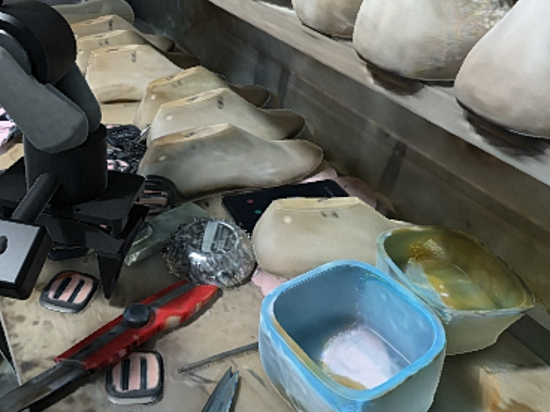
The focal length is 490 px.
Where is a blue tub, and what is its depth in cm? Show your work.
Position in the image: (371, 370)
Endpoints: (292, 407), (409, 291)
Apparent span = √((409 - 292)² + (407 - 291)²) = 165 px
Real span ≈ 11.7 cm
Distance = focal length × real span / apparent span = 490 × 11.7 / 165 = 34.7 cm
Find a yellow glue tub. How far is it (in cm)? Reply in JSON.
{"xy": [450, 261], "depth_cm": 45.9}
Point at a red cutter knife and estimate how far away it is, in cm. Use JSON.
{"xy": [183, 294], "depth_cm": 41.6}
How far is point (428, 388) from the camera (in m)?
0.327
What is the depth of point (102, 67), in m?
0.699
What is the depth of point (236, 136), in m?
0.548
